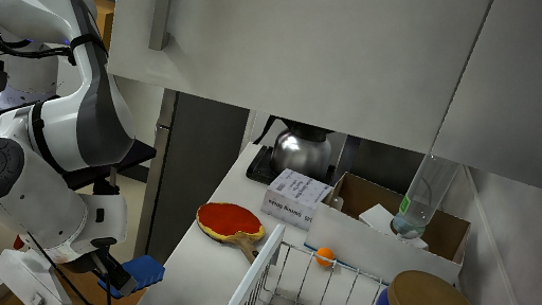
From the viewpoint of this photo, the clear bottle located at 435,179 is 107.0 cm away.
Between the dish rack located at 252,276 and the red paddle located at 244,231, the greater distance from the camera belongs to the red paddle.
The spot at 254,37 appears at a camera distance of 52.2 cm.
The spot at 382,158 is at a depth of 135.2 cm.
From the red paddle located at 244,231 to the dish rack located at 252,276 it is 33.9 cm.
The spot at 377,234 appears at a camera distance of 113.3 cm.
Looking through the camera, the spot at 263,220 is about 127.8 cm away.
